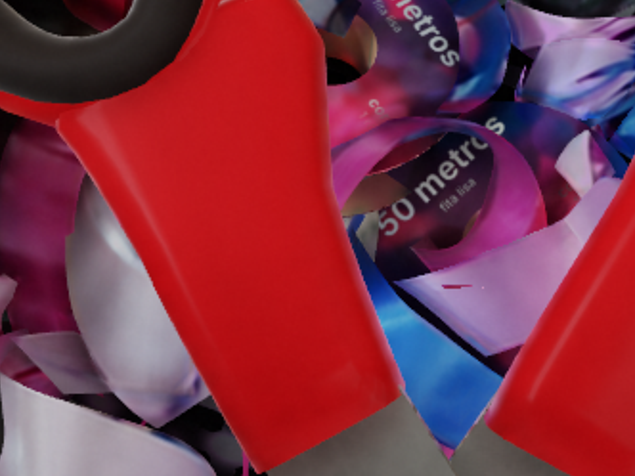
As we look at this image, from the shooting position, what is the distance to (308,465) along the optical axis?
9.3 cm

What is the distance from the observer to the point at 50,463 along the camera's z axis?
0.344m

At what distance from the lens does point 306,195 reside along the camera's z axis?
0.091 metres

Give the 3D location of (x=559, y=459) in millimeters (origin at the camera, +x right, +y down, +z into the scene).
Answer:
(20, 18, 86)

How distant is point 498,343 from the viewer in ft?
1.163

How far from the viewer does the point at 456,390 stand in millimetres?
344

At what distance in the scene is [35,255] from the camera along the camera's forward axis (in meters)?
0.386

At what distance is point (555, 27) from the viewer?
385 mm

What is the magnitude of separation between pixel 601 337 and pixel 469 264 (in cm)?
26.6

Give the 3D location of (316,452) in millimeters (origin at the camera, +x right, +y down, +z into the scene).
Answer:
(0, 18, 93)

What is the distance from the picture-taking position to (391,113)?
35.8cm
